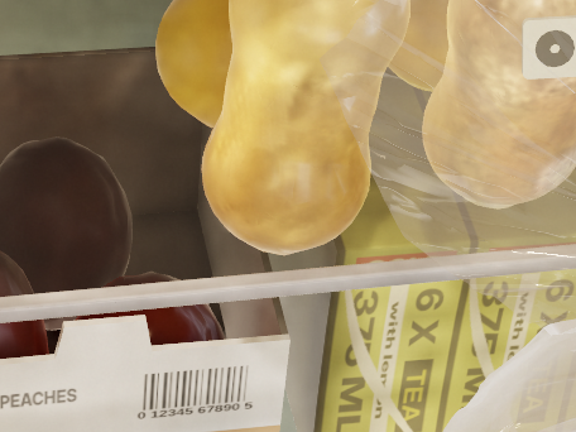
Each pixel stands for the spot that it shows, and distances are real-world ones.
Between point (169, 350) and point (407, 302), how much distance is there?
0.096 m

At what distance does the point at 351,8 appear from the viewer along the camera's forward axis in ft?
2.370

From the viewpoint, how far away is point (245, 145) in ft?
2.475

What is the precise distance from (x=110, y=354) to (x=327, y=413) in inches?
4.29

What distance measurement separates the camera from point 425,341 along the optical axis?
0.913 meters

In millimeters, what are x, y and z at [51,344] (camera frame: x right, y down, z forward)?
(-104, 57, 1006)

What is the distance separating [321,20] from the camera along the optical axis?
0.721m

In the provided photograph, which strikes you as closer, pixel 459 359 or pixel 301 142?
pixel 301 142

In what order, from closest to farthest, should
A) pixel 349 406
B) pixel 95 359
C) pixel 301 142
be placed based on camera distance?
1. pixel 301 142
2. pixel 95 359
3. pixel 349 406

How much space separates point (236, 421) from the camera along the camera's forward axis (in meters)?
0.912

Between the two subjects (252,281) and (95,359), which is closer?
(252,281)

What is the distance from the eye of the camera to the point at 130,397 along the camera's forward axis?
2.917 ft

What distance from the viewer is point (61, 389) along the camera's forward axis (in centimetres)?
87.8

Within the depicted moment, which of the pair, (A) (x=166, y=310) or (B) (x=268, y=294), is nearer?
(B) (x=268, y=294)

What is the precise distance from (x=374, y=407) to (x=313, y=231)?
0.187 metres

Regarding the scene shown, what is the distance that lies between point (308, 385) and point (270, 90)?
0.759ft

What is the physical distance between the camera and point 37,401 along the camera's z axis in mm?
879

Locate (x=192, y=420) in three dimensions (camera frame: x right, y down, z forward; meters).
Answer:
(-0.038, 0.081, 0.906)

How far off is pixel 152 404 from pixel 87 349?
0.044m

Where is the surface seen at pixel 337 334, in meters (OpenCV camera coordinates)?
(0.020, 0.047, 0.900)

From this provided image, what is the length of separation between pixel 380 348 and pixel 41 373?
13.8cm

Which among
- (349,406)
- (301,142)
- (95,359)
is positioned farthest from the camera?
(349,406)

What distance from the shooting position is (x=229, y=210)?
2.511 feet
